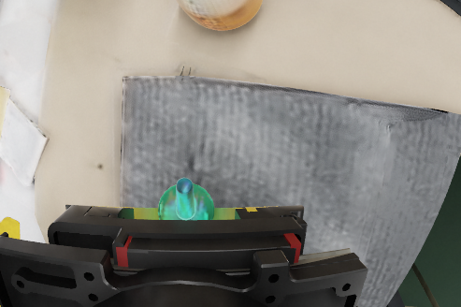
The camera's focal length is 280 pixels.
Measured along the approach axis, the fingertips are short of the white packet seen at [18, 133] by 16 cm.
To line the gripper up with the white packet, it needs to move 22 cm to the left.
On the wrist cam picture, the white packet is away from where the fingers aim, vertically, by 3 cm up.
